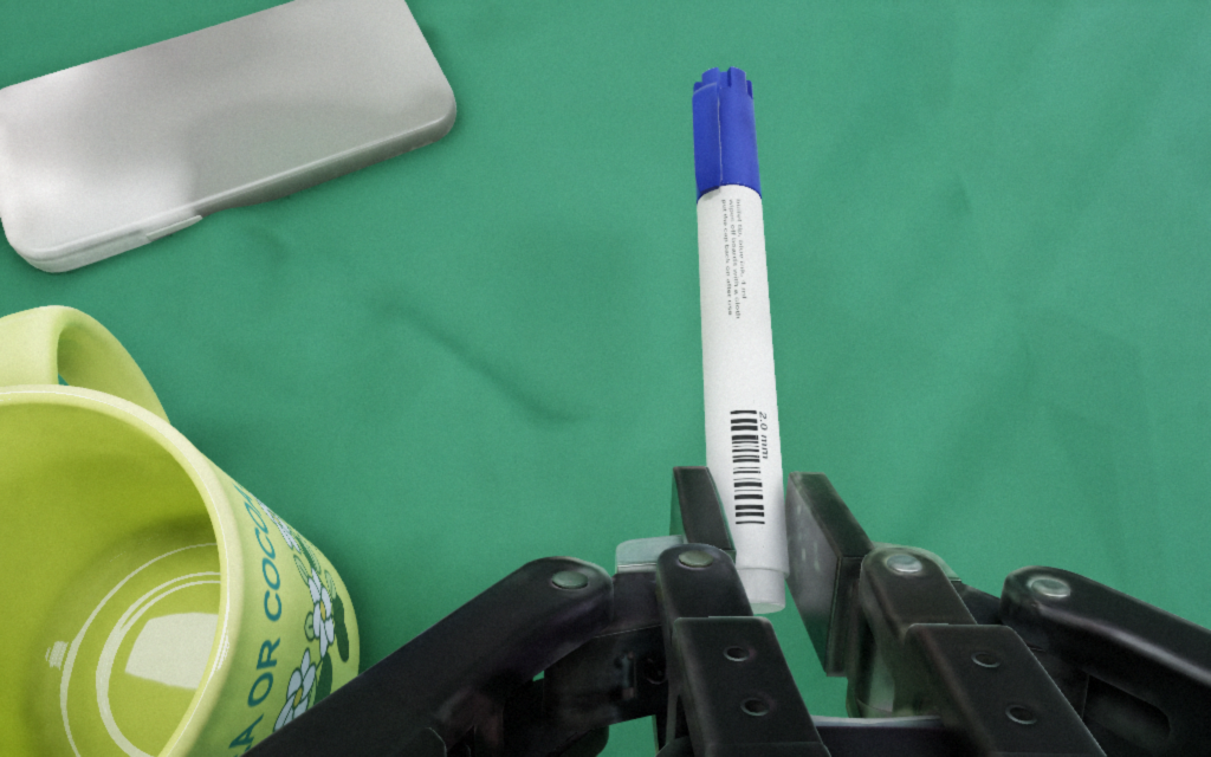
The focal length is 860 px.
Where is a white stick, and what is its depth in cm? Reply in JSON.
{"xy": [751, 511], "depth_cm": 16.2}
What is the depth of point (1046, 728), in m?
0.084
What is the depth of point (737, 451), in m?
0.168
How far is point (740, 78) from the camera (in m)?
0.210
